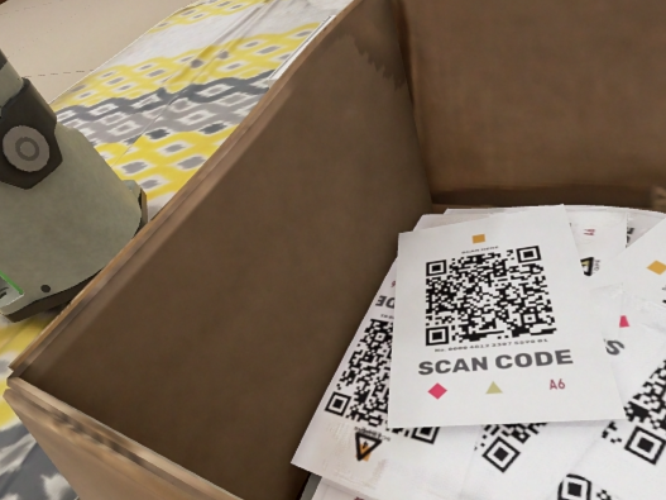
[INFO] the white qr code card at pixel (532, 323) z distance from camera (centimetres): 25
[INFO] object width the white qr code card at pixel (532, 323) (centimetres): 10
